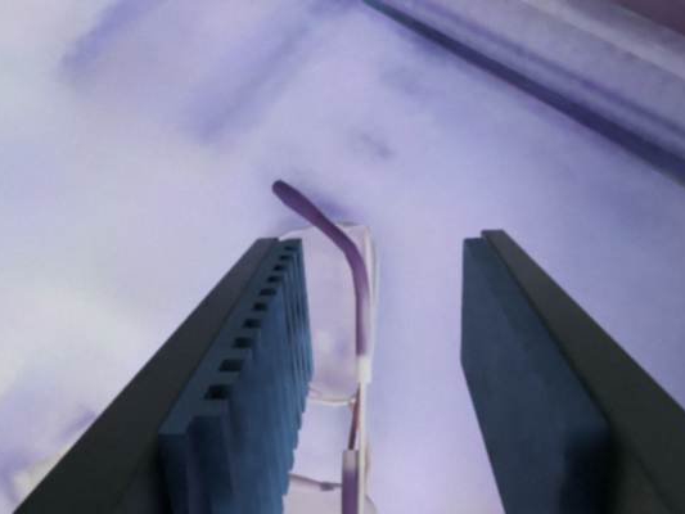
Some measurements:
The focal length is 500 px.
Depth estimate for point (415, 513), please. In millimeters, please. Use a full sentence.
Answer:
Relative to the camera, point (415, 513) sits at a depth of 130 millimeters.
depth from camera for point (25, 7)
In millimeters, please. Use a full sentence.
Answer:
The z-distance from the camera to point (25, 7) is 204 millimeters.
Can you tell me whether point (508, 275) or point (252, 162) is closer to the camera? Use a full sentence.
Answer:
Looking at point (508, 275) and point (252, 162), the camera sits closer to point (508, 275).
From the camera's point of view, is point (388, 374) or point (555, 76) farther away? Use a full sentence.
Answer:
Of point (555, 76) and point (388, 374), the one sitting further away is point (555, 76).
